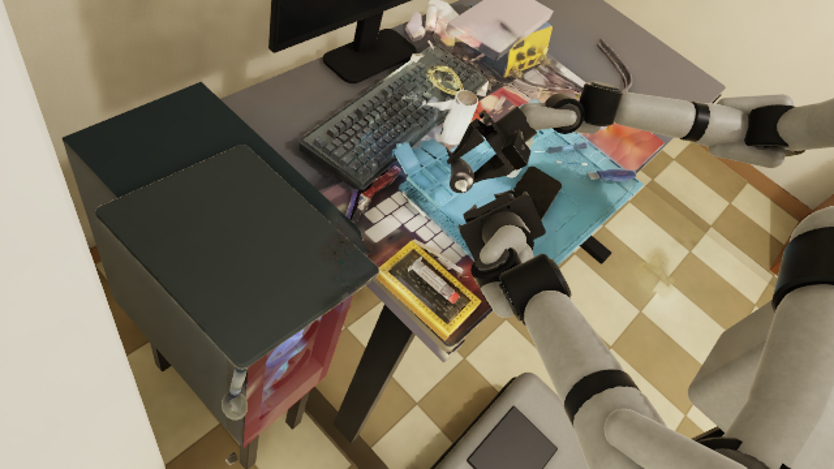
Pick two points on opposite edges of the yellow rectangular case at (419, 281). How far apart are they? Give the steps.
True span ≈ 15.3 cm
Opposite edges: (392, 256), (463, 321)
Span in pixels = √((463 − 392)² + (321 − 256)²) = 96 px
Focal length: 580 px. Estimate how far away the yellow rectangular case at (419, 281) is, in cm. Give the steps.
Distance = focal length × true span / span in pixels = 580 × 15.3 / 96 = 92.4 cm
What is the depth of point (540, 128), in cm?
93.1
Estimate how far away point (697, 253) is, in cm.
227.5
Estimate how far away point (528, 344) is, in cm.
183.4
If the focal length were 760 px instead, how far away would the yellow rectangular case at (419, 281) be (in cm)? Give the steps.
Distance = focal length × true span / span in pixels = 760 × 15.3 / 96 = 121.1 cm
